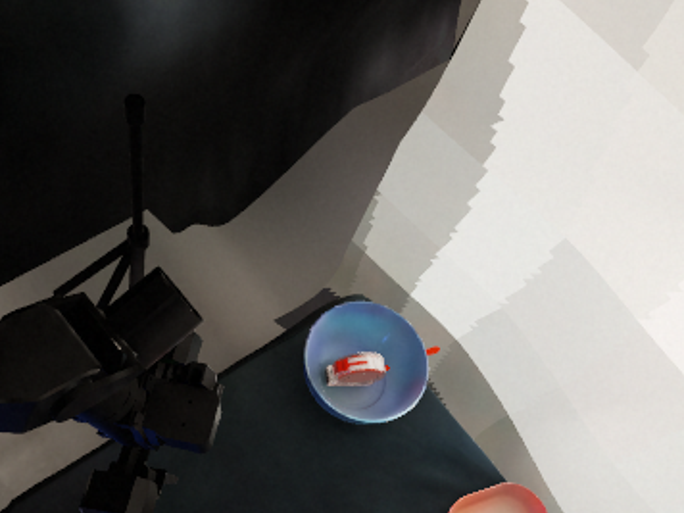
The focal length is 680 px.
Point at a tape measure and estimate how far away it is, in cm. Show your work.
Pixel: (367, 367)
Opposite edges: (324, 374), (387, 365)
Apparent size = √((387 − 324)² + (374 − 365)²) = 64 px
Actual size ≈ 7.8 cm
Depth = focal length × actual size / apparent size = 680 × 7.8 / 64 = 82.9 cm
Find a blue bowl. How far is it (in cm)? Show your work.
Pixel: (400, 348)
Opposite edges: (303, 363), (428, 363)
Apparent size = 428 − 303 = 125 px
Actual size ≈ 14.7 cm
Depth = focal length × actual size / apparent size = 680 × 14.7 / 125 = 80.0 cm
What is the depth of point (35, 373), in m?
0.433
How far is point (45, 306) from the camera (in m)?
0.463
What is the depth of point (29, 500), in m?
0.743
